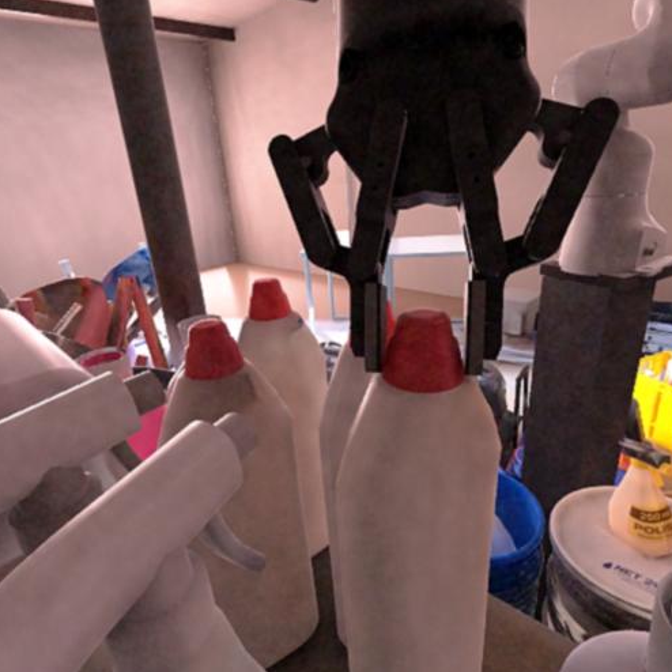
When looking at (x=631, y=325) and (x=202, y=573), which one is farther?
(x=631, y=325)

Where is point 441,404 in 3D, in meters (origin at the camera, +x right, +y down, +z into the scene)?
(0.041, 0.027, 0.173)

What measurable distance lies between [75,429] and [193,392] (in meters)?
0.083

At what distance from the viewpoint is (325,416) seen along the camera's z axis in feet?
0.873

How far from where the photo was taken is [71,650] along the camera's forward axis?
0.309 ft

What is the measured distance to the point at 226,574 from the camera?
0.903 feet

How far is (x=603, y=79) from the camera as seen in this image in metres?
0.748

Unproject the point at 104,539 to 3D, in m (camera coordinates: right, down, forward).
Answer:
(-0.057, 0.050, 0.104)

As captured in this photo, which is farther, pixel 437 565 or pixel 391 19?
pixel 437 565

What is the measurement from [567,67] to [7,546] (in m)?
1.014

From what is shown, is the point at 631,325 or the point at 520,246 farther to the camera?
the point at 631,325

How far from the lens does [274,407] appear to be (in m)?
0.264

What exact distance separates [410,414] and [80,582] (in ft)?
0.384

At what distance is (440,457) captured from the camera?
0.586 ft

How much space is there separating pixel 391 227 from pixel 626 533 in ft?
2.899

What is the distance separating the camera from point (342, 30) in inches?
6.75

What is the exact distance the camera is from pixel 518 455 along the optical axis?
1.387m
